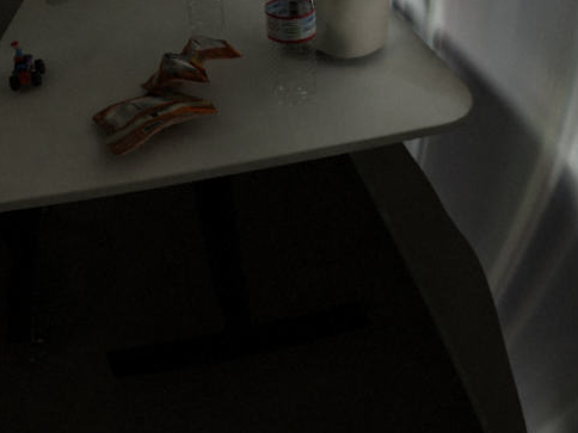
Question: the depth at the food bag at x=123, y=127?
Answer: 60.6 cm

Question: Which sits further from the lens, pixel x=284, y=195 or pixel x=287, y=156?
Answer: pixel x=284, y=195

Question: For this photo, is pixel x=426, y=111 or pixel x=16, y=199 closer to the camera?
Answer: pixel x=16, y=199

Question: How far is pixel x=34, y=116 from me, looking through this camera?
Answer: 67.0 cm

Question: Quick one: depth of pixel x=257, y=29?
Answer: 82.8 cm

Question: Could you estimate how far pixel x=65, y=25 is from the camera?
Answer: 88.9 cm

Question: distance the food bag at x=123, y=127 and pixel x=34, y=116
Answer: 18.7 cm

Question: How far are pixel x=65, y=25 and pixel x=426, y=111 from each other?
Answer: 73.6 cm

